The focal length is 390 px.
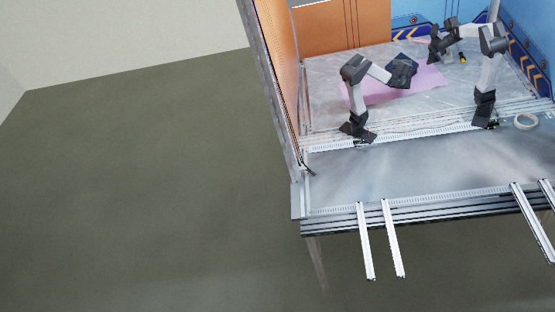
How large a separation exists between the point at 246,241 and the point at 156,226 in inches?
29.03

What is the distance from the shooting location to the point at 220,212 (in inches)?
110.66

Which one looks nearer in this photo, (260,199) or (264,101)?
(260,199)

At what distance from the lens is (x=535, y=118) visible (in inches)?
69.98

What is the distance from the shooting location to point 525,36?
2.008 m

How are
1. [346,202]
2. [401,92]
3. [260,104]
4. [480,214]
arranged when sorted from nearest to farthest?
[480,214], [346,202], [401,92], [260,104]

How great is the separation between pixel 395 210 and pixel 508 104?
862 mm

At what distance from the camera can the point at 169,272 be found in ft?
8.427

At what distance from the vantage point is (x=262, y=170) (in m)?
2.998

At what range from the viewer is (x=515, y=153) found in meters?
1.696

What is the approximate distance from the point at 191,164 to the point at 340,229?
1890 mm

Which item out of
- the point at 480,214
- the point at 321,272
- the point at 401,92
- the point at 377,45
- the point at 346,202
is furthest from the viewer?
the point at 377,45

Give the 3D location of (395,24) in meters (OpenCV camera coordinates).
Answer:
(0.738, -0.820, 2.396)

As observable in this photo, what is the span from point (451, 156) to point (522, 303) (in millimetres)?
911

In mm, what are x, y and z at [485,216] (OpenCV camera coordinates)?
(837, 243, 1542)

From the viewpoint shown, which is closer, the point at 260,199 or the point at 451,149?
the point at 451,149

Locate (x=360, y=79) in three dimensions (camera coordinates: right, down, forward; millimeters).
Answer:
(366, -338, 1699)

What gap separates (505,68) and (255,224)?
1779 millimetres

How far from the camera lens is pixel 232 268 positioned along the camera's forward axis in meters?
2.483

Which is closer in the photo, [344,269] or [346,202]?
[346,202]

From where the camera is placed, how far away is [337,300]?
7.207 feet

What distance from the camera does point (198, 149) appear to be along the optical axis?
3327 mm

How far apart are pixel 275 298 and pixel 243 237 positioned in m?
0.498
